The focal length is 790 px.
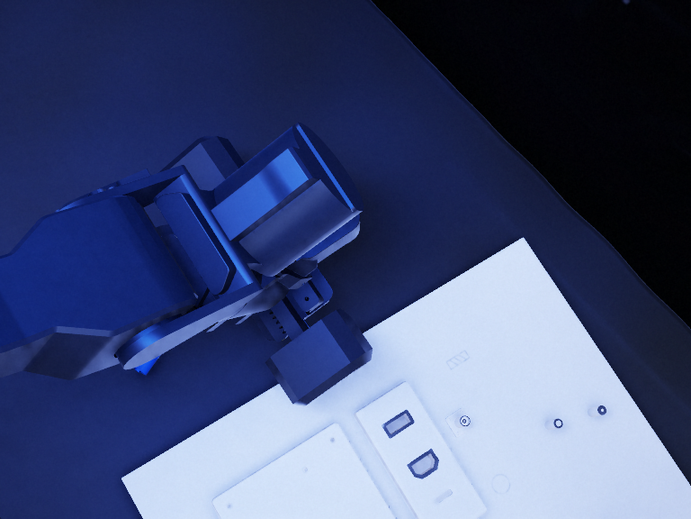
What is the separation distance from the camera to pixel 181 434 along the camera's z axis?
0.606 meters

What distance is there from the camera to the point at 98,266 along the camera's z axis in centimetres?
34.0

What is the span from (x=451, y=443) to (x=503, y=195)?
0.224 meters

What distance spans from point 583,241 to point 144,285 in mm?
462

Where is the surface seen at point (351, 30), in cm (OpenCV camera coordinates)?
(0.5, -21.1, 72.8)

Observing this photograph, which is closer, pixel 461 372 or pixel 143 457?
pixel 143 457

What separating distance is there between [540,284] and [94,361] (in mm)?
434

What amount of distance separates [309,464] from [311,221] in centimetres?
26.8

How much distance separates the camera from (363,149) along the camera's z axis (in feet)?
2.289

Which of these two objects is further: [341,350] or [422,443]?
[422,443]

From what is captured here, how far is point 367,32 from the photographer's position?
28.70 inches

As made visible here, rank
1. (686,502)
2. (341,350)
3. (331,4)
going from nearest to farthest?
(341,350) → (686,502) → (331,4)

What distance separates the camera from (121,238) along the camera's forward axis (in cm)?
35.2

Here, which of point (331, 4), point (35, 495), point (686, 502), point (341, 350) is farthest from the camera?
point (331, 4)

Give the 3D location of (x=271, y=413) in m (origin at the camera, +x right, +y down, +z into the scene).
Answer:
(-0.058, 0.119, 0.614)

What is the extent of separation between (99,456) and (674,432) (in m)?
0.468

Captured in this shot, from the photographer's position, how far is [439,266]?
678 millimetres

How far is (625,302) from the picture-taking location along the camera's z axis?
0.693 meters

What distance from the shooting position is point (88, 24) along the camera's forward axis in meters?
0.690

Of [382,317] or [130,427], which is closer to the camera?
[130,427]

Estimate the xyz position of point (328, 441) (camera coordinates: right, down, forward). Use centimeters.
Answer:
(-1.3, 13.9, 60.6)

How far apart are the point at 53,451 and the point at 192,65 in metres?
0.341

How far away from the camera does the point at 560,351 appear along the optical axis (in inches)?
26.25
